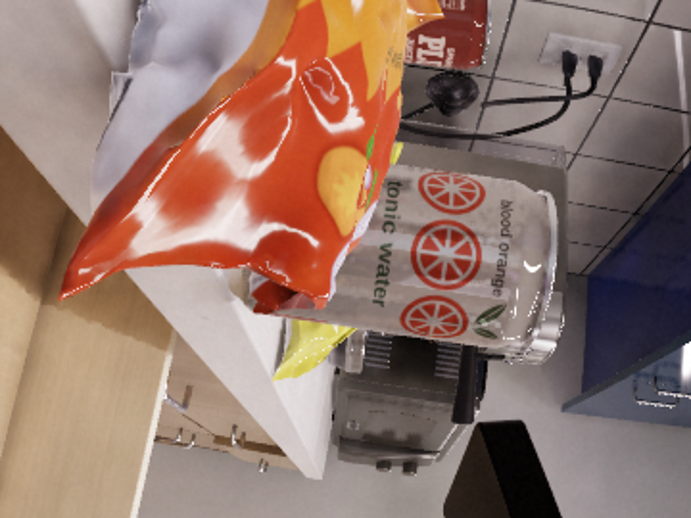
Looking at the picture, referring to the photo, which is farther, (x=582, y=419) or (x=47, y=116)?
(x=582, y=419)

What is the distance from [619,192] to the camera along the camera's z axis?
1.43 metres

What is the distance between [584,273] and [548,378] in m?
0.30

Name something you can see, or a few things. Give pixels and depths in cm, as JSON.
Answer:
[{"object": "orange snack bag", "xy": [256, 165], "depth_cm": 11.1}, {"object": "portafilter handle", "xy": [465, 417], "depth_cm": 91.4}]

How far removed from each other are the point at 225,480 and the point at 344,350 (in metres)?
0.95

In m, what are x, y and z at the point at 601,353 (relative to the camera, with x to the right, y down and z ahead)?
(0.627, 0.222, 1.663)

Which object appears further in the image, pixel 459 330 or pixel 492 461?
pixel 459 330

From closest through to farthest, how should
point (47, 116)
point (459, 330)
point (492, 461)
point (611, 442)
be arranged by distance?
point (492, 461) < point (47, 116) < point (459, 330) < point (611, 442)

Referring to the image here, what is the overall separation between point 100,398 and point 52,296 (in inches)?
2.90

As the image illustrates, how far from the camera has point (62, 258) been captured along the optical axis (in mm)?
426

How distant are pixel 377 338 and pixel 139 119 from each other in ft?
3.97

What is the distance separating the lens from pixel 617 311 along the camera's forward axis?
159.9 centimetres

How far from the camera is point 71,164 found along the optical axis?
16.1 cm

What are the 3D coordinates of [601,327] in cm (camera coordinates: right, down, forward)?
(63.6, 16.2, 169.7)

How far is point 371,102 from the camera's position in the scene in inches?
5.05

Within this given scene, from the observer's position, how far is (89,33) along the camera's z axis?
0.11 metres

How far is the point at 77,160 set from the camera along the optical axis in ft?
0.52

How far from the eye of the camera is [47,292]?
0.42 meters
